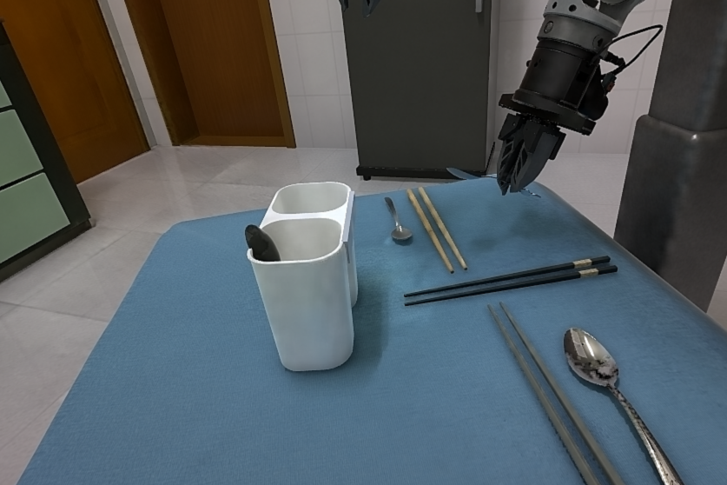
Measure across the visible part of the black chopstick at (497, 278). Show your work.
True size ≈ 24.2 cm
Edge pixels: (403, 296), (610, 258)
Size in the image = √((610 − 403)² + (296 − 258)²) = 210 px
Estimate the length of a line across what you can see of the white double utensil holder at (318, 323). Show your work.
True size ≈ 19.7 cm
Edge pixels: (300, 183), (304, 371)
Size in the image = √((304 − 300)² + (371 − 183)²) = 188 px
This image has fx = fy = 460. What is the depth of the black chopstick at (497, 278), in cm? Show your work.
Depth = focal length × true size / size in the image = 460 × 24.2 / 210 = 53.0 cm
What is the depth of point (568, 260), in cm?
53.9
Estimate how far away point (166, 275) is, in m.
0.593
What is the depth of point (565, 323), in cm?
44.7
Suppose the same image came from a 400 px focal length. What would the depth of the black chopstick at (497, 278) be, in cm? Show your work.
Depth = focal length × true size / size in the image = 400 × 24.2 / 210 = 46.1 cm
